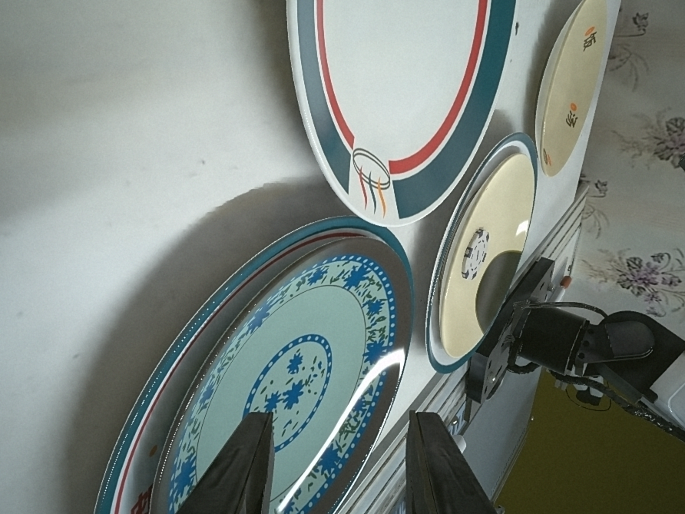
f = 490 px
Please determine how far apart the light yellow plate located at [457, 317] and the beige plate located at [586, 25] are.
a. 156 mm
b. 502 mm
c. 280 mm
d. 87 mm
c
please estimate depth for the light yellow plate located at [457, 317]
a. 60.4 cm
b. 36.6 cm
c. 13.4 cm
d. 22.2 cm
b
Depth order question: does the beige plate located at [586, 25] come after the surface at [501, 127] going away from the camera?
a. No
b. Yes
b
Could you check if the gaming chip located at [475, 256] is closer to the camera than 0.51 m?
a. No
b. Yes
b
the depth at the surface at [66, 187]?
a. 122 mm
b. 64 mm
a
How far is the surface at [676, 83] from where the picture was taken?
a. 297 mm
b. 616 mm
b
